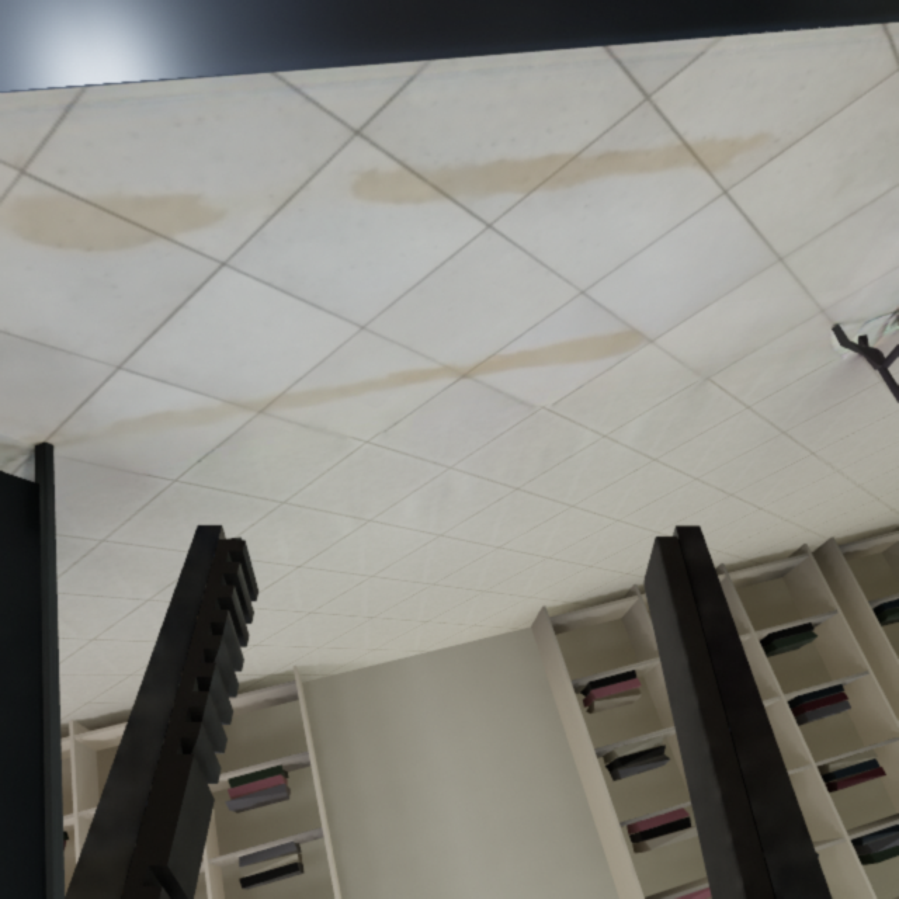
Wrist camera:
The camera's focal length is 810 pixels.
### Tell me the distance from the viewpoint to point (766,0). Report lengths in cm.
28.3cm

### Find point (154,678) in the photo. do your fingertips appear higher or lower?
Higher

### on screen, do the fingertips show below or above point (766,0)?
Below

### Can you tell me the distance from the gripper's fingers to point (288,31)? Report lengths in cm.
19.7cm

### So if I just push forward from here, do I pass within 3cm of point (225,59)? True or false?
False

